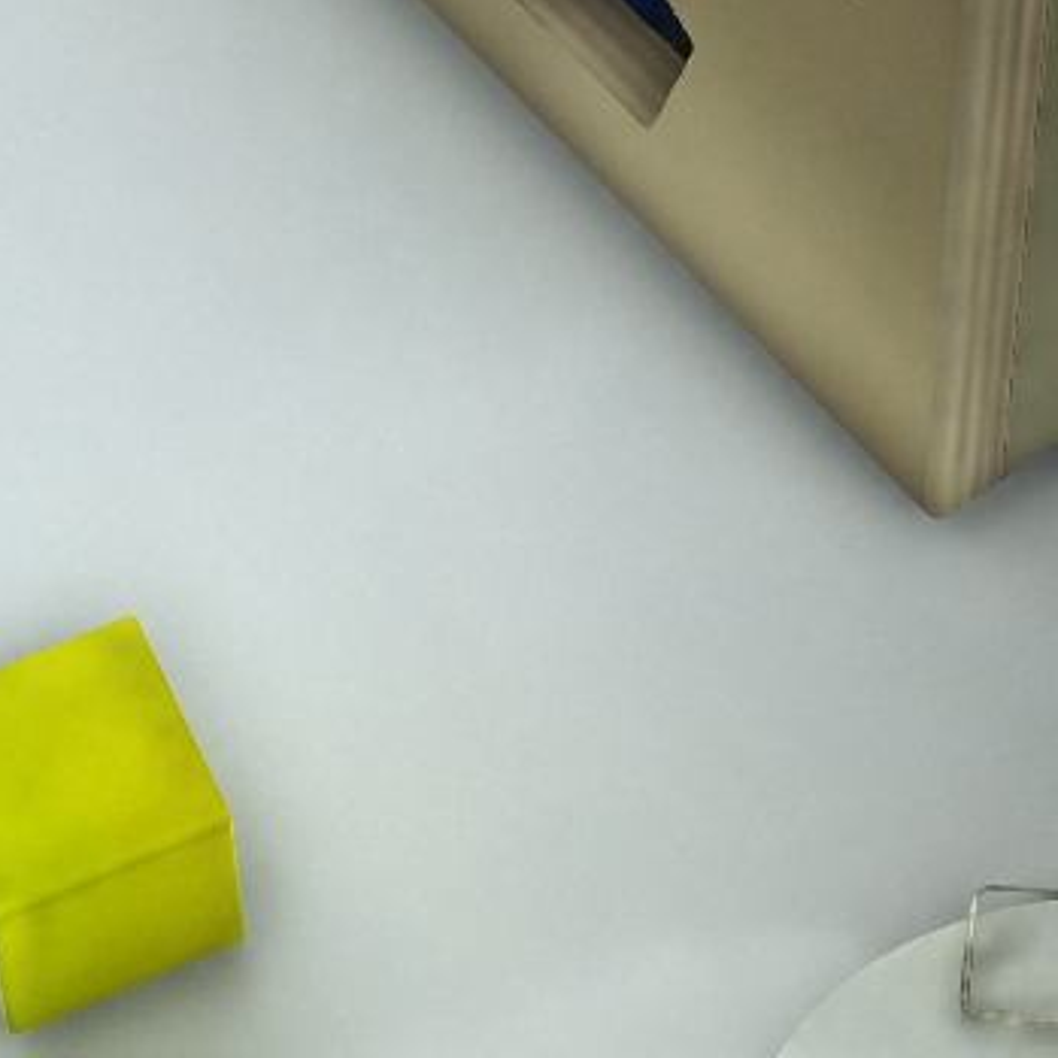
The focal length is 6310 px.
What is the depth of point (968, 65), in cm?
67.5
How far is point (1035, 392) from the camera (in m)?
0.742
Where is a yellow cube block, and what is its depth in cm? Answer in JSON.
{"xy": [119, 856], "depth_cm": 69.8}
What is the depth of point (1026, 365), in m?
0.735
